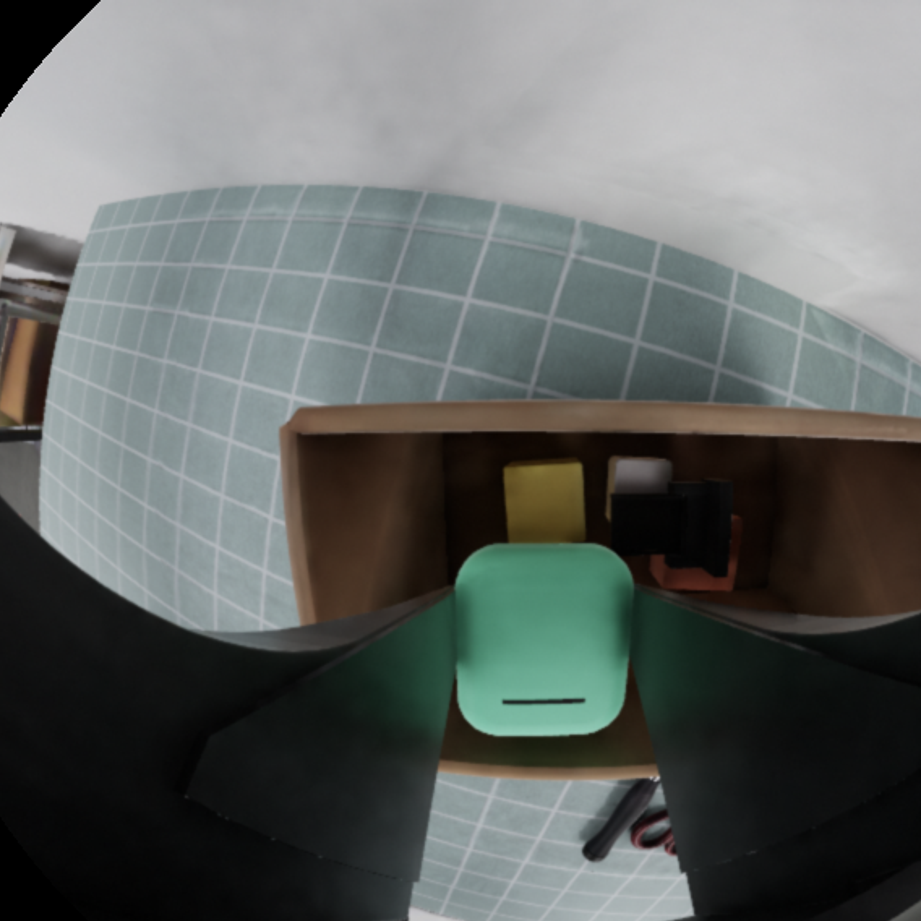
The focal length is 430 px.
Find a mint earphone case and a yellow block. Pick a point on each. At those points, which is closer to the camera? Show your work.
Mint earphone case: pixel (545, 628), depth ≈ 9.4 cm
Yellow block: pixel (545, 506), depth ≈ 18.8 cm
Comparison: 9.4 < 18.8
Closer: mint earphone case
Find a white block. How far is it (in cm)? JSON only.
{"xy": [626, 474], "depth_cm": 18.5}
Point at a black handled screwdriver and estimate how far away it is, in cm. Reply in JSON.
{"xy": [597, 848], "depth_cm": 22.2}
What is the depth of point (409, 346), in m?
0.227
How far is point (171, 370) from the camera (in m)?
0.246
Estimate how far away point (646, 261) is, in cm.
21.2
